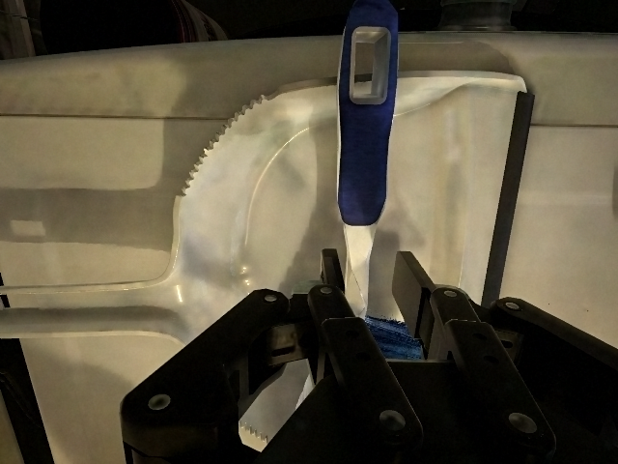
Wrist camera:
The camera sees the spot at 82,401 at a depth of 31.3 cm.
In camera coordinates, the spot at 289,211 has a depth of 24.5 cm.
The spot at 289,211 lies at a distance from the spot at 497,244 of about 13.6 cm.
